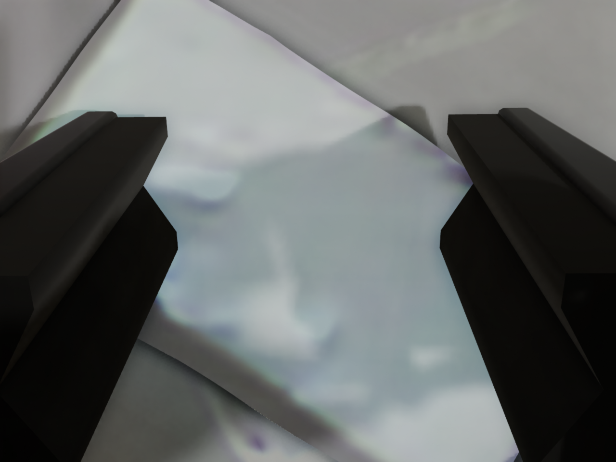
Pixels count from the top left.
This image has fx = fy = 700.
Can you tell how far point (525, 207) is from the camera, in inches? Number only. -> 2.7
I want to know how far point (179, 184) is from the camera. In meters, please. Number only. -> 0.115
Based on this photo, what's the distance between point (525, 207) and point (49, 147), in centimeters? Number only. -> 5.6
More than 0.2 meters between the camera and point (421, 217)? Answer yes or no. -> no
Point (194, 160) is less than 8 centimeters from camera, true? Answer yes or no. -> no
